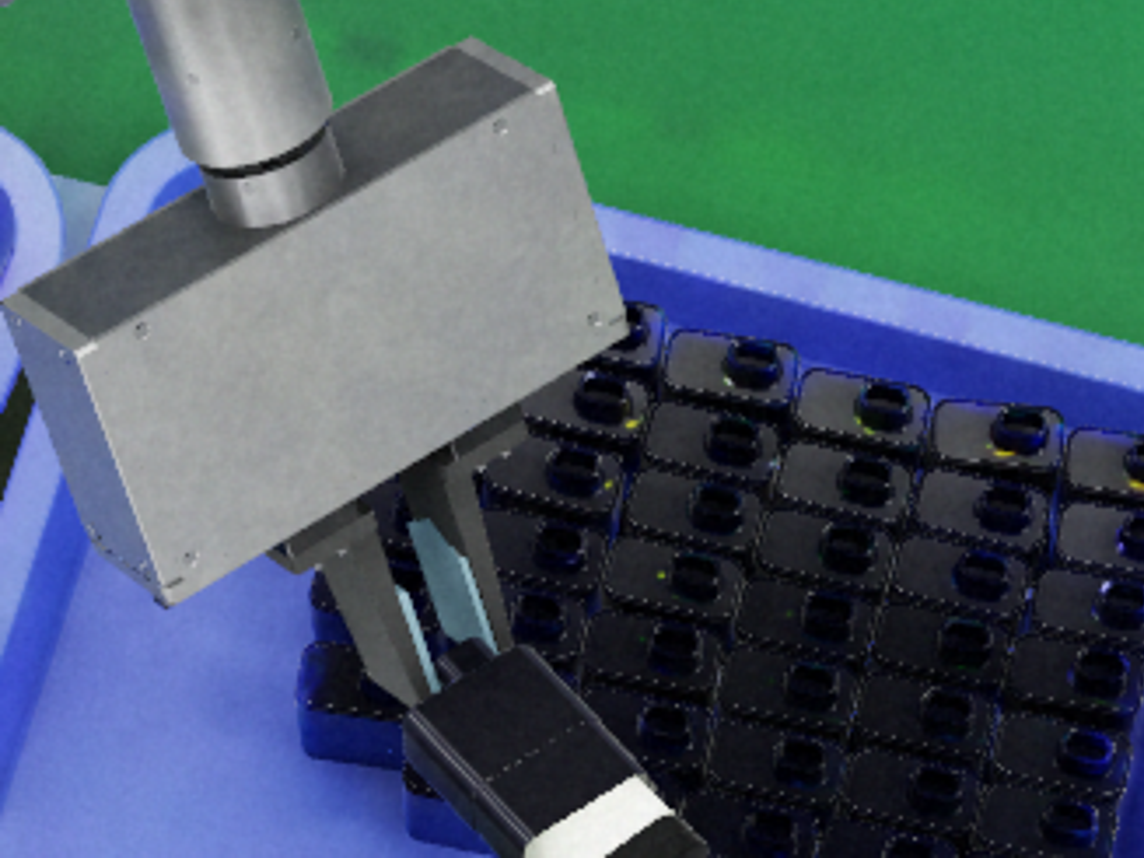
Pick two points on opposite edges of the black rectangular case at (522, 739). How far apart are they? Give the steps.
Physical span ≈ 4.5 cm
Edges: (450, 804), (575, 693)
Apparent span = √((575 - 450)² + (804 - 693)²) = 167 px
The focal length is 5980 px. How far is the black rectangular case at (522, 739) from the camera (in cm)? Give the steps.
Depth = focal length × physical span / apparent span = 5980 × 4.5 / 167 = 161.1 cm
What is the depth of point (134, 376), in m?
1.55
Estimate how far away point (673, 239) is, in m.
1.96
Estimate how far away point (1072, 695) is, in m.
1.90
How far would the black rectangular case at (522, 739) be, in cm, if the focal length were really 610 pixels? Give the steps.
Depth = focal length × physical span / apparent span = 610 × 4.5 / 167 = 16.4 cm
